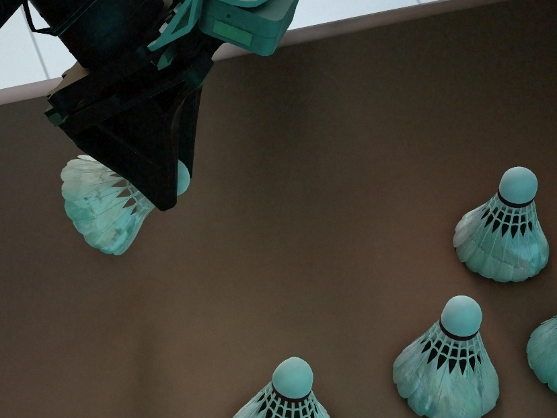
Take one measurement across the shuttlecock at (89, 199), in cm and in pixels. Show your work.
Real span ≈ 5.4 cm
Endpoints: (63, 183), (137, 231)
Span in the image = sqrt((137 - 63)^2 + (231 - 183)^2) = 88 px
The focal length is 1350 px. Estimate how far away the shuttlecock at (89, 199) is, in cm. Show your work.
Depth = focal length * real span / span in the image = 1350 * 5.4 / 88 = 82.8 cm
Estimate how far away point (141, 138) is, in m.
0.764
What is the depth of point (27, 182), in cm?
89.9
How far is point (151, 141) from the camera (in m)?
0.762
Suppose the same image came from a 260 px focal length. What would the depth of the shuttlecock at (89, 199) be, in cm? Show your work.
Depth = focal length * real span / span in the image = 260 * 5.4 / 88 = 16.0 cm
